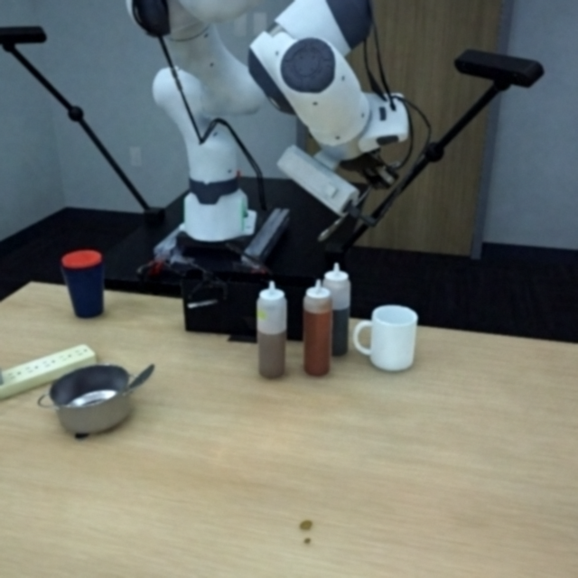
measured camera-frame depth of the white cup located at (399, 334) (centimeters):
109.8
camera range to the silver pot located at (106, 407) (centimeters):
94.9
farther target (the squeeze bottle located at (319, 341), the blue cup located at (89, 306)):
blue cup
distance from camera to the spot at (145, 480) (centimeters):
87.6
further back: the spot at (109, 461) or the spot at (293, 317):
spot at (293, 317)
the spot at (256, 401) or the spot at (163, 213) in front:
spot at (256, 401)
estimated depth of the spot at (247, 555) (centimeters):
75.9
